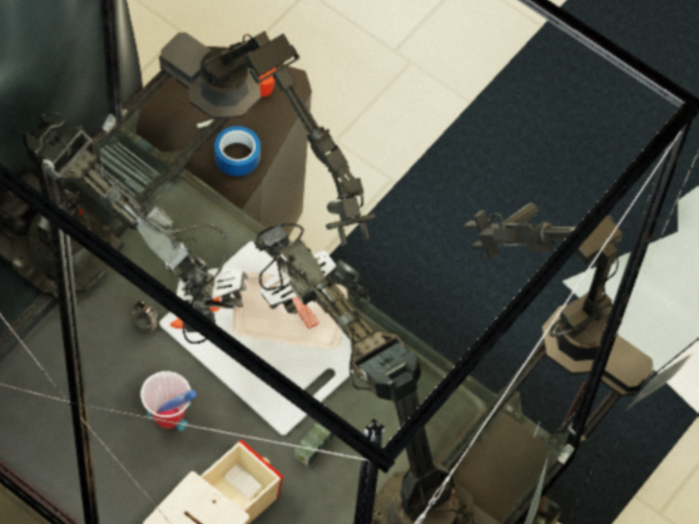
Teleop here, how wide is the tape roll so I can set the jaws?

About 0.3 feet

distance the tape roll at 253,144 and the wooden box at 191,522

About 3.4 feet

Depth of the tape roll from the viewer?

About 16.4 feet

